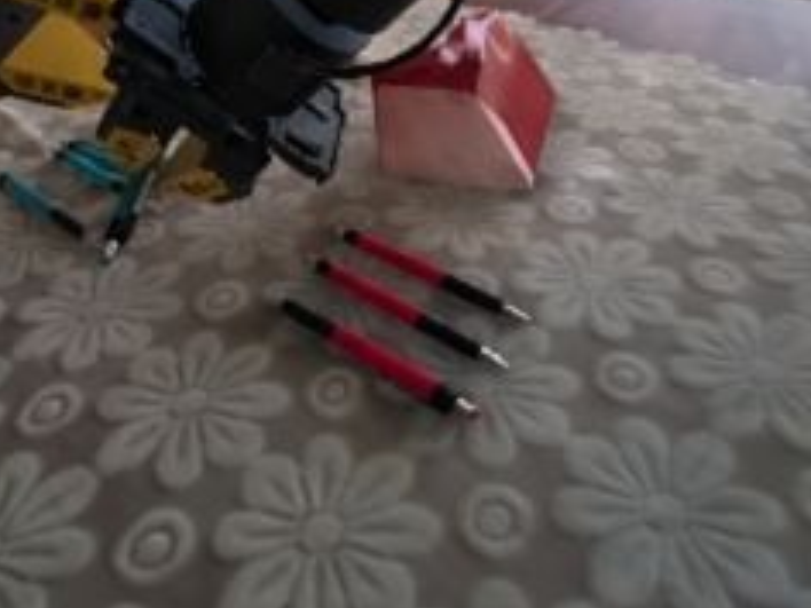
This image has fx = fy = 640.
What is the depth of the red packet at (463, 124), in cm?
45.0
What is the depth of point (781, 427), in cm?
29.0
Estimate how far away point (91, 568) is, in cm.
25.1
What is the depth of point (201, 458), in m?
0.287
